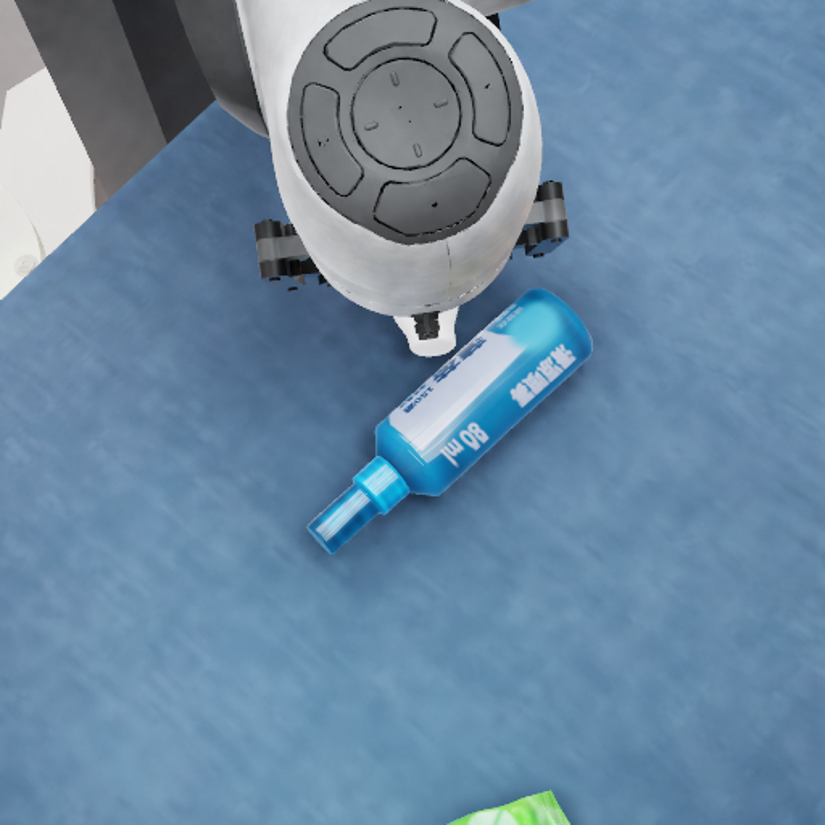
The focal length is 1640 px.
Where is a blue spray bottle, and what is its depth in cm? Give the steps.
Location: (429, 418)
Opposite edges: (396, 471), (572, 311)
Size in pixels = √((572 - 396)² + (471 - 311)²) = 238 px
Real size ≈ 11.2 cm
Depth = focal length · real size / size in pixels = 1640 · 11.2 / 238 = 77.2 cm
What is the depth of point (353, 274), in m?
0.53
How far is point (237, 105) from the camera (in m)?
0.53
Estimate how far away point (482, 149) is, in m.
0.47
